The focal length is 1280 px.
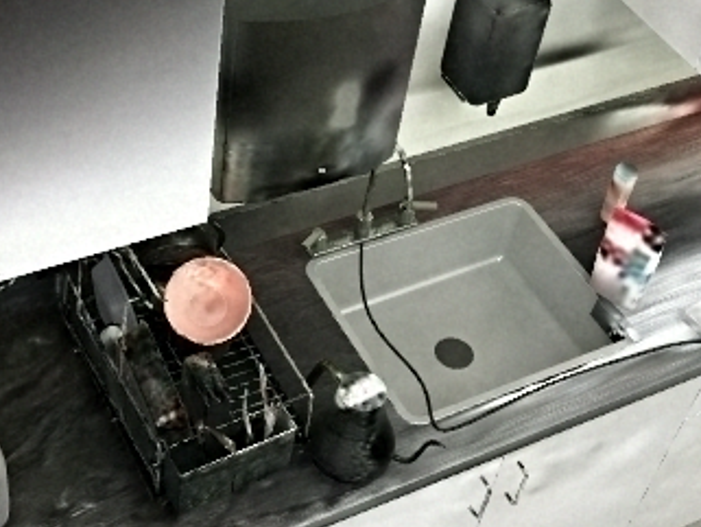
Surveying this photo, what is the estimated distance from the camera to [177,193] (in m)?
1.820

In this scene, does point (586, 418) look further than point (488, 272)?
No

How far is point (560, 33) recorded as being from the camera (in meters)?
2.541

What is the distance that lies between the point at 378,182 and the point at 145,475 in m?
0.790

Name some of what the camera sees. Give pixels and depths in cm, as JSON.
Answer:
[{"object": "black gooseneck kettle", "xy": [359, 429], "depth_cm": 209.5}]

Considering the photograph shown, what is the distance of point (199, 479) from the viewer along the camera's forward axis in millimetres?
1980

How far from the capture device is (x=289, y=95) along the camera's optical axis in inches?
77.17

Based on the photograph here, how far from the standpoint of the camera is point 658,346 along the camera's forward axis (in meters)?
2.395

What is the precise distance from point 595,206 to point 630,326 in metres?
0.328

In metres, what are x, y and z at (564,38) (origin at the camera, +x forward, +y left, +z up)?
(2.558, -0.425, 0.448)

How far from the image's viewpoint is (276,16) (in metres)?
1.854

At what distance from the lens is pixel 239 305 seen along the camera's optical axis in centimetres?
219.3

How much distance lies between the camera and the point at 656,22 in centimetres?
235.5

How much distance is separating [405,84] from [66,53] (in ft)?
2.362

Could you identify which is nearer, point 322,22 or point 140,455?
point 322,22

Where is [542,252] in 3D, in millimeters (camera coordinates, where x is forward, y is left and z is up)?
(2655, -393, 24)

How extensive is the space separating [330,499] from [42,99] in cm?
89.1
